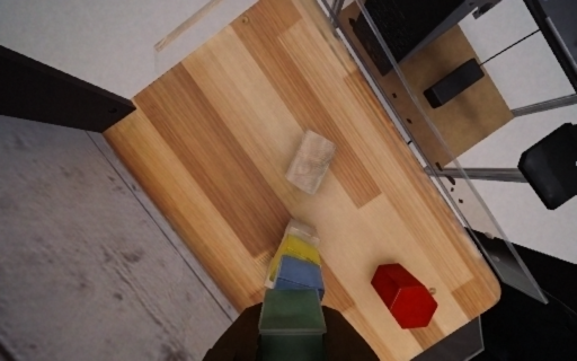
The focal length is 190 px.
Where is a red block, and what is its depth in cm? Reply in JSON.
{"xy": [417, 311], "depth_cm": 16.0}
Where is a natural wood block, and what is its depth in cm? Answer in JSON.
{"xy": [304, 165], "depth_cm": 16.1}
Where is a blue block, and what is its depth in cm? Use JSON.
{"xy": [305, 272], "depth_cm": 11.9}
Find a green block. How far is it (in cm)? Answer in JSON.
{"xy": [303, 328], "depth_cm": 7.9}
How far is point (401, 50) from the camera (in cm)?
43.1
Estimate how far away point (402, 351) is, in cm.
20.5
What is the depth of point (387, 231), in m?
0.196
